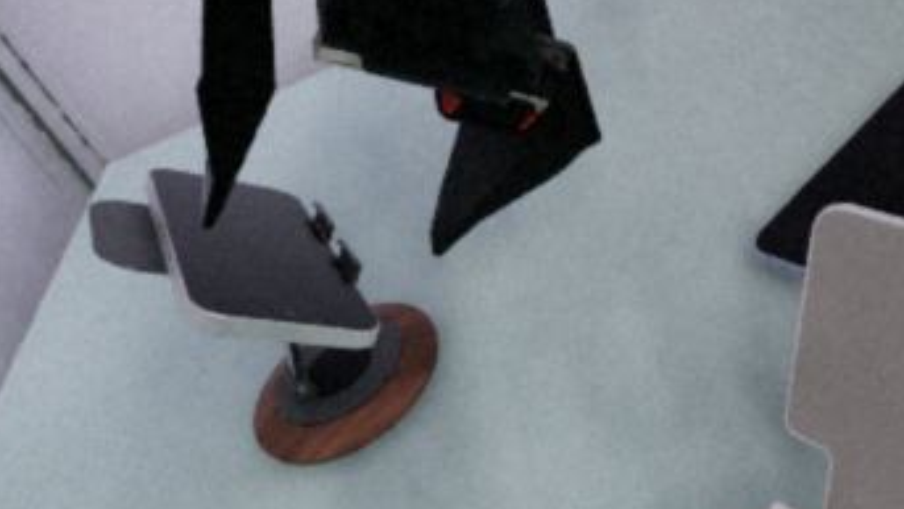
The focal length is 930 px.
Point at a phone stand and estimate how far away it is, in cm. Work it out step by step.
Pixel: (309, 420)
Endpoints: (253, 428), (439, 343)
Span in pixels = sqrt((439 - 253)^2 + (428 - 343)^2) = 205 px
True span: about 9.4 cm
Depth = focal length * true span / span in pixels = 930 * 9.4 / 205 = 42.6 cm
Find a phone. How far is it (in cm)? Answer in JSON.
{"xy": [267, 257], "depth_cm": 37.2}
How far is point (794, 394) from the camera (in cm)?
25.4
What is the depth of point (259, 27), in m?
0.287
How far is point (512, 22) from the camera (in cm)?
31.8
